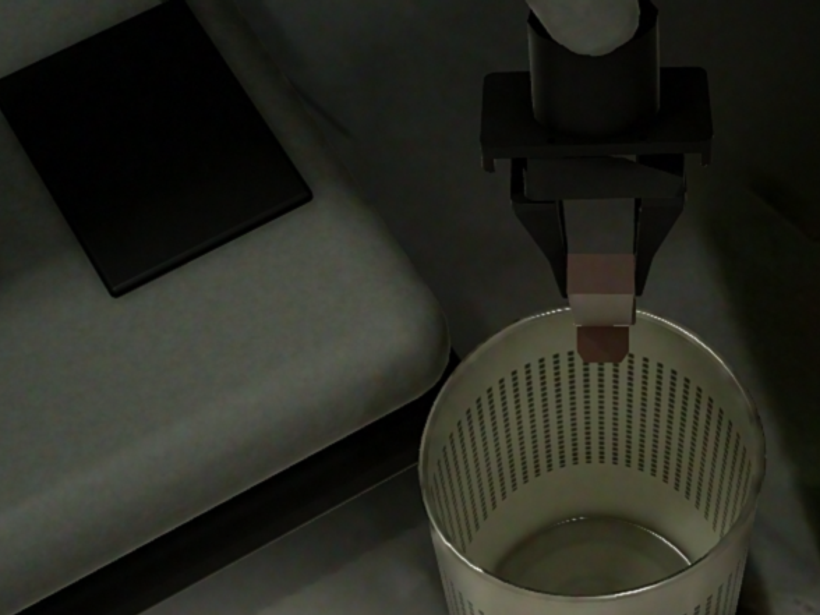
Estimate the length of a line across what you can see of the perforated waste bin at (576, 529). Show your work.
Real span ≈ 19.6 cm
Edge pixels: (422, 503), (743, 570)
Span in the image = √((743 - 422)² + (570 - 503)²) = 328 px
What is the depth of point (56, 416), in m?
1.315
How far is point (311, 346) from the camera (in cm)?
133.9
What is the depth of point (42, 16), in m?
1.462
